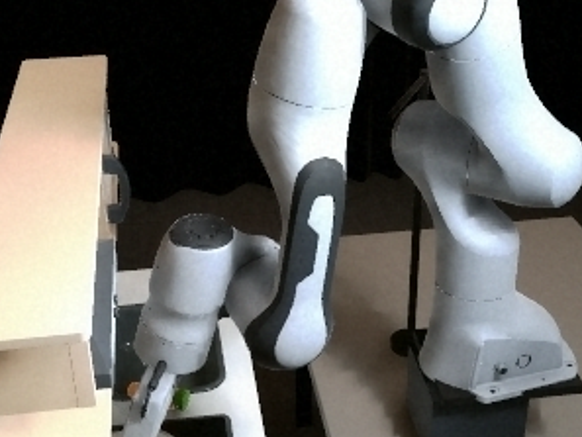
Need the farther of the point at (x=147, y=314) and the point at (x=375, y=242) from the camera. The point at (x=375, y=242)
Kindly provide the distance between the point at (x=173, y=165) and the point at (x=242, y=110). 0.3 m
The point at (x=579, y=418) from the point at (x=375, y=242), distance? 0.6 m
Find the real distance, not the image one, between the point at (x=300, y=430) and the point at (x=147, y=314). 1.1 m
